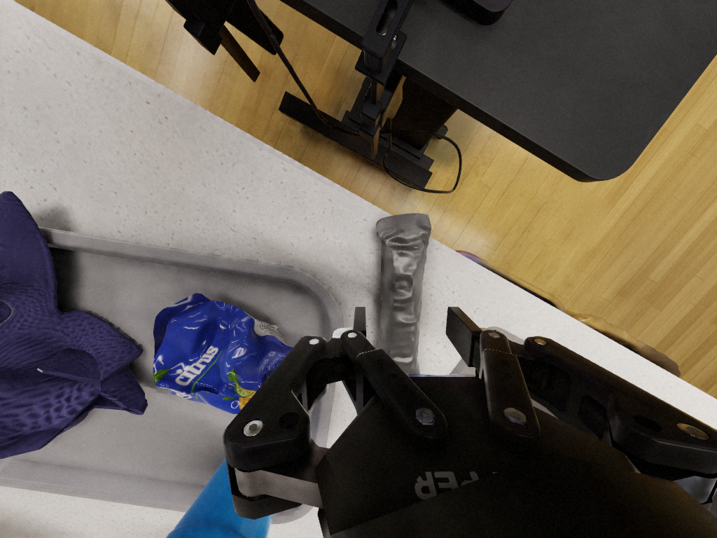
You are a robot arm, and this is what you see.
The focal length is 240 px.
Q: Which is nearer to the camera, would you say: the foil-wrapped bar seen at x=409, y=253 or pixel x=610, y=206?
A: the foil-wrapped bar seen at x=409, y=253
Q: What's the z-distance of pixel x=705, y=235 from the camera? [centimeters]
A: 102.1cm
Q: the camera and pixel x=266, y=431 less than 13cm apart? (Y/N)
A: Y
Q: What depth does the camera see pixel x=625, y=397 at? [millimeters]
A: 78mm
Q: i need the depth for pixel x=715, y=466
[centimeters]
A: 6.2cm
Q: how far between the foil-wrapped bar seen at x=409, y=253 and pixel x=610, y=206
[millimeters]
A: 1329mm
